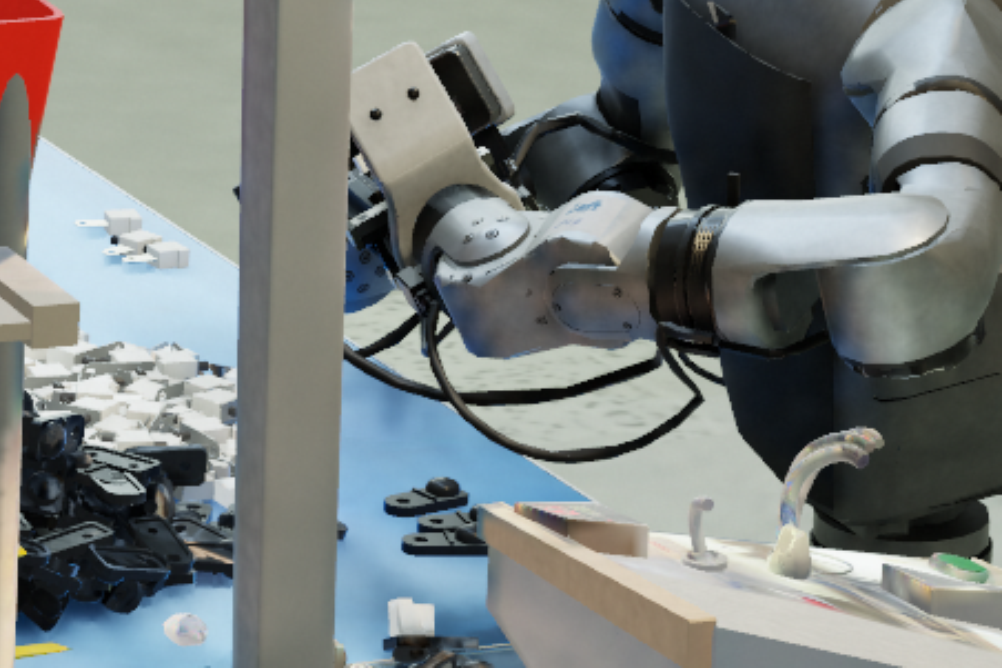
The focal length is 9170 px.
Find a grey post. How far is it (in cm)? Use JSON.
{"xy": [304, 56], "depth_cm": 402.0}
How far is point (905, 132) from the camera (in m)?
4.078
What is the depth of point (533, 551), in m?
3.859
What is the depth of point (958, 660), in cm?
380.9
